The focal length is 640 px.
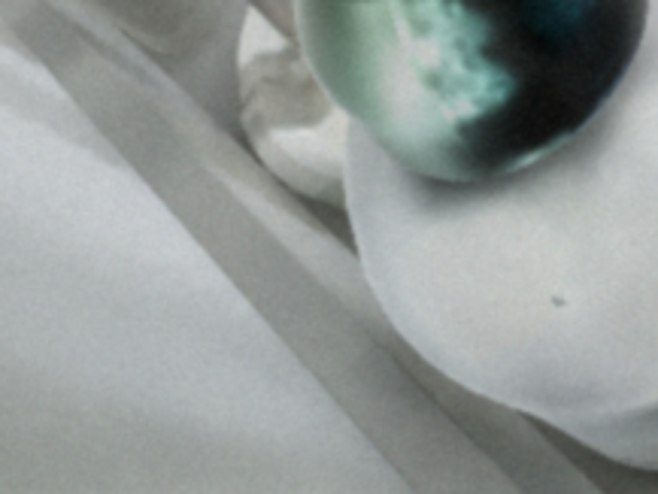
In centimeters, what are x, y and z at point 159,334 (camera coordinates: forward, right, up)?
(14.2, -2.9, -1.9)

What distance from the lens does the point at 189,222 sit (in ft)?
0.768

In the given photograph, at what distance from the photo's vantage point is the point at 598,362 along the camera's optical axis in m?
0.097

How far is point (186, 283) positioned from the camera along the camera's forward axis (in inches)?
7.21

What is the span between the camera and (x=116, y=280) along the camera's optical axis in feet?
0.508

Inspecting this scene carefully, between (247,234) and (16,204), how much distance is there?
0.068 meters

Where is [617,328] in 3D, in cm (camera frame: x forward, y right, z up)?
(9.3, 4.5, -1.2)

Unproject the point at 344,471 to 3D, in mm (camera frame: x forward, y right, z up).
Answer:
(135, 4, -47)

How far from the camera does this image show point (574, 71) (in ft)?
0.253

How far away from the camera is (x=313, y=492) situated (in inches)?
4.64

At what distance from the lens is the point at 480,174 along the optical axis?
90 millimetres

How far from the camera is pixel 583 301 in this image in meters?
0.092

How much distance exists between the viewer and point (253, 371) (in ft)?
0.510
